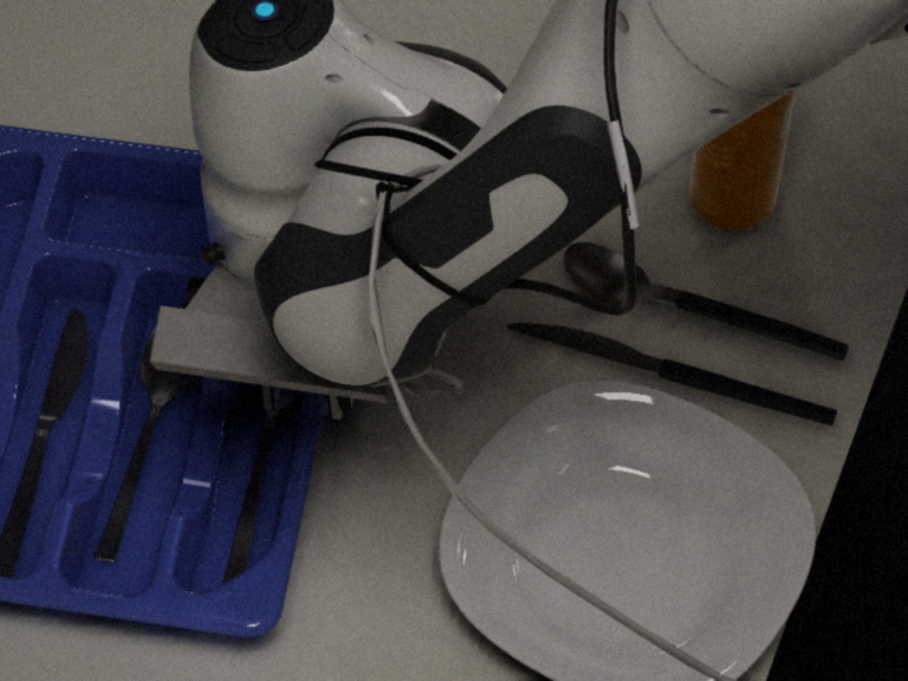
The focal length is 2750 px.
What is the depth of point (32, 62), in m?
1.925
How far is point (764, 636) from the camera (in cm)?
161.2
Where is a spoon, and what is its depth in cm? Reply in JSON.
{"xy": [166, 386], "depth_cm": 176.7}
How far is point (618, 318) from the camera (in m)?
1.787
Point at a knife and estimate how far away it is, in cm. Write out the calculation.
Location: (743, 394)
Endpoints: (523, 322), (834, 421)
Size in the image = sqrt((834 - 523)^2 + (421 - 322)^2) = 326 px
Actual size ≈ 20.8 cm
Distance = focal length * actual size / size in the image = 2750 * 20.8 / 326 = 175.5 cm
